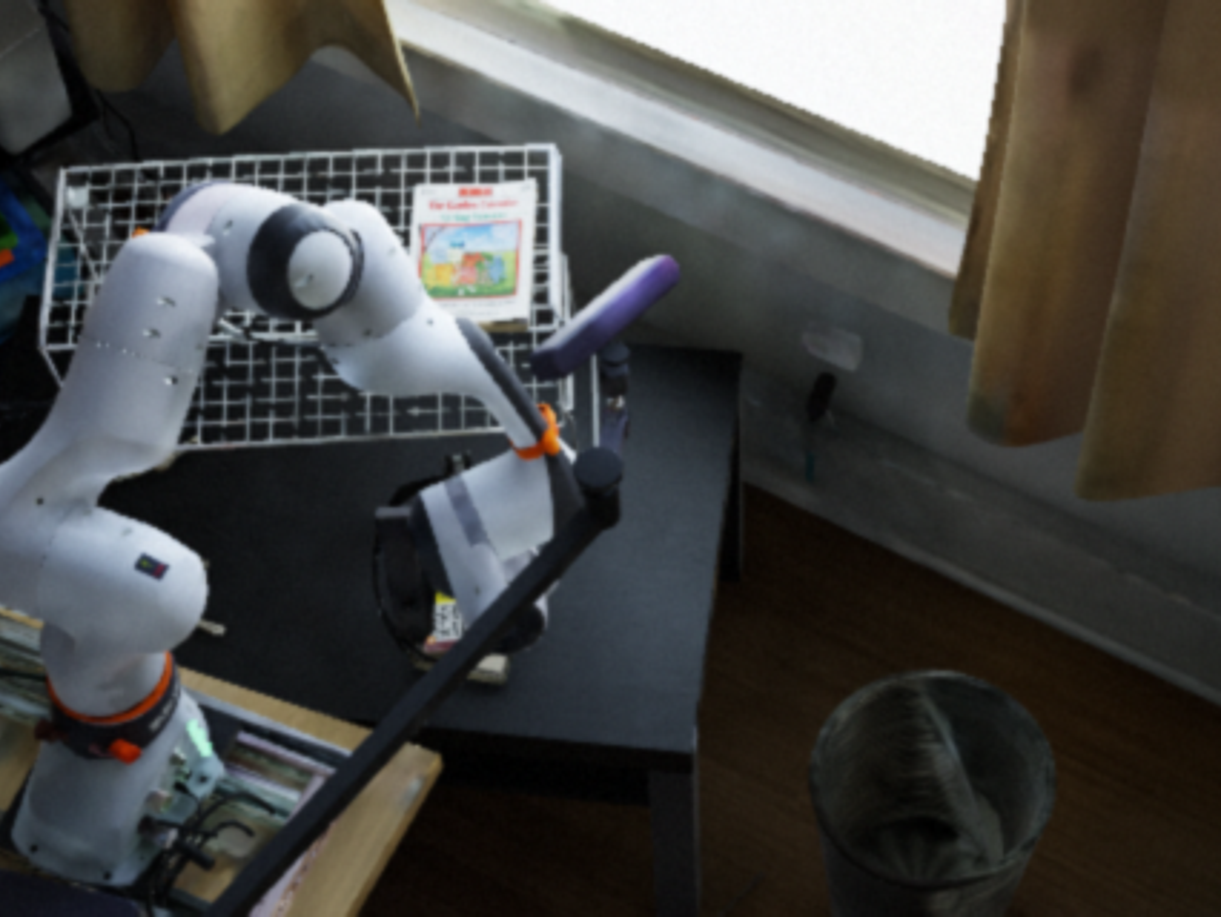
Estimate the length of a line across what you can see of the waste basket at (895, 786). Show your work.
True size ~ 27.1 cm
Opposite edges: (811, 793), (1054, 793)
Apparent size = 1054 - 811 = 243 px
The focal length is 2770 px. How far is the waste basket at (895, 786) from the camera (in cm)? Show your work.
Depth = focal length * true size / apparent size = 2770 * 27.1 / 243 = 308.9 cm
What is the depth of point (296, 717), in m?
2.774
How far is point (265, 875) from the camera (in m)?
2.265
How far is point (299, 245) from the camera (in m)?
2.399
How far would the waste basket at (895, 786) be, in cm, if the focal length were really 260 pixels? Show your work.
Depth = focal length * true size / apparent size = 260 * 27.1 / 243 = 29.0 cm
